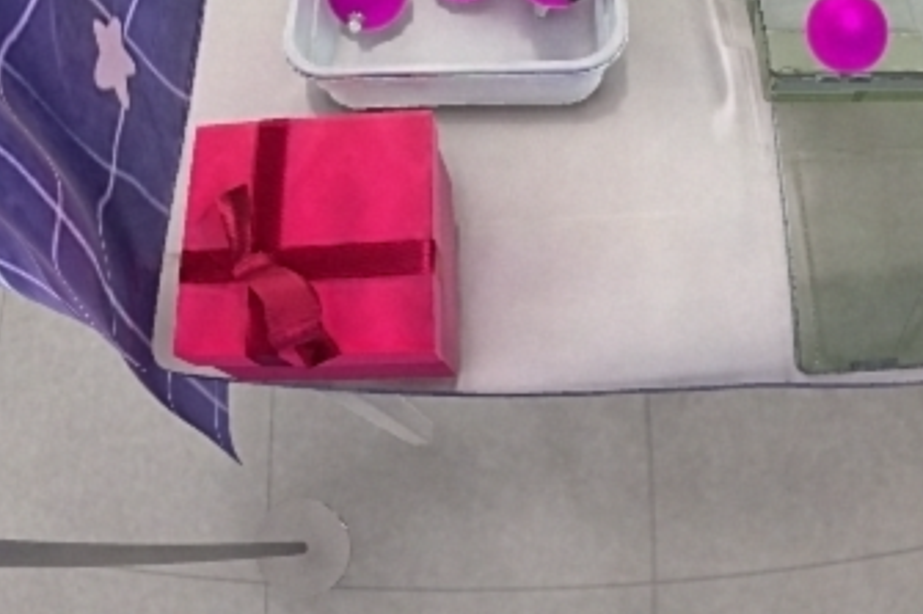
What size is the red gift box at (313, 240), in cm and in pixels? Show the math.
Real size ≈ 14.8 cm
Endpoints: (182, 246), (440, 235)
Apparent size = sqrt((440 - 182)^2 + (246 - 235)^2) = 258 px
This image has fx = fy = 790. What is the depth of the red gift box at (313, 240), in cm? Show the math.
Distance = focal length * real size / apparent size = 790 * 14.8 / 258 = 45.3 cm
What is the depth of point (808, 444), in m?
1.065
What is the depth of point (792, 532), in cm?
102.3
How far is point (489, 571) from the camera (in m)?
1.103
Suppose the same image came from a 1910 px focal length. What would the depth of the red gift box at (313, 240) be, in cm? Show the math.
Distance = focal length * real size / apparent size = 1910 * 14.8 / 258 = 109.6 cm
